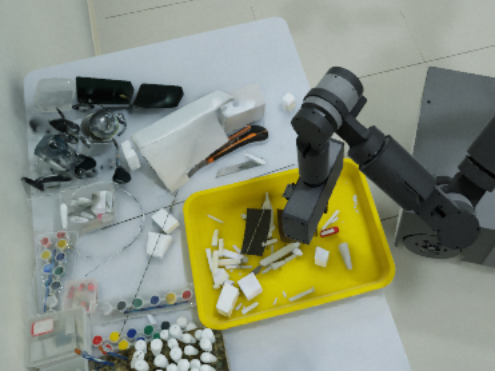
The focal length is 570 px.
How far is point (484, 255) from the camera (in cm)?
174.3
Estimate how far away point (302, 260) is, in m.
1.071
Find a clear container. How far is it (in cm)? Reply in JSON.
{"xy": [74, 220], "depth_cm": 107.2}
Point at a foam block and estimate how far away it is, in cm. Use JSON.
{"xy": [232, 119], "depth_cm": 118.2}
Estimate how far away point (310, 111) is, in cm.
74.6
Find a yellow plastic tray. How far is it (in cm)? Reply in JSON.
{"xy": [348, 199], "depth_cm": 113.7}
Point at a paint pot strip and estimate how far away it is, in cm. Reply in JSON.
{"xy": [168, 299], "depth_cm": 101.4}
